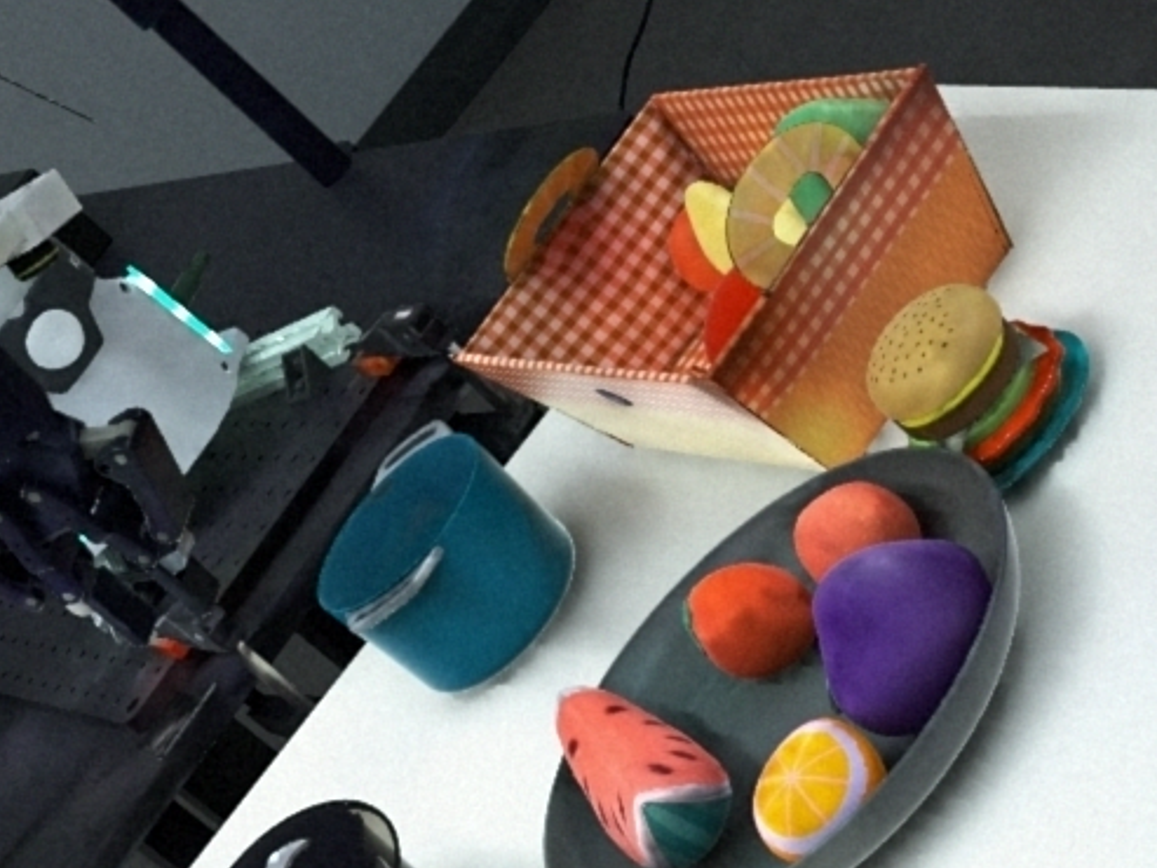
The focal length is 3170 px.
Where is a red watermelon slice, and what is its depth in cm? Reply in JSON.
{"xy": [660, 796], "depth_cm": 125.7}
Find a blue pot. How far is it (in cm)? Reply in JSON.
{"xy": [454, 606], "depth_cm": 155.2}
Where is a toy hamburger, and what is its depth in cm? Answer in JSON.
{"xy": [949, 331], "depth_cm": 131.5}
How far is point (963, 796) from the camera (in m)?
1.211
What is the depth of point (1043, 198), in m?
1.471
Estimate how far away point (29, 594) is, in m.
1.425
